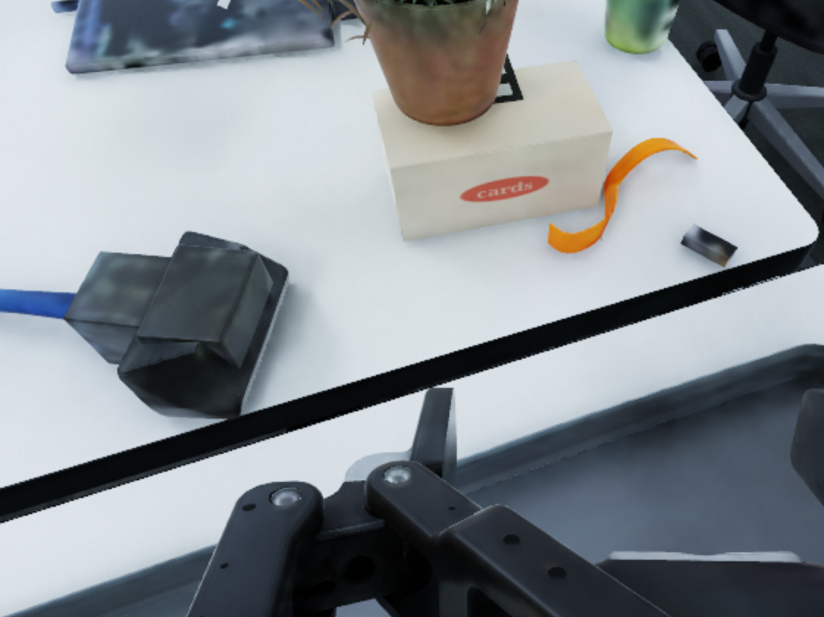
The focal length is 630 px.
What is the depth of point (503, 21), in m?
0.322
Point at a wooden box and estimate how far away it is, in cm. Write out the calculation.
Location: (498, 166)
Edges: (385, 160), (606, 119)
Size in pixels = √((606 − 385)² + (160 − 119)²) = 225 px
Actual size ≈ 13.3 cm
Depth = focal length × actual size ÷ size in pixels = 630 × 13.3 ÷ 225 = 37.2 cm
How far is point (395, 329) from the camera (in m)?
0.375
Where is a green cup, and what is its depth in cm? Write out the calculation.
Location: (642, 16)
Edges: (605, 5), (675, 14)
Size in pixels = √((675 − 605)² + (14 − 5)²) = 71 px
Actual size ≈ 5.4 cm
Depth = focal length × actual size ÷ size in pixels = 630 × 5.4 ÷ 71 = 47.9 cm
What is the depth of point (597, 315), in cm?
39.0
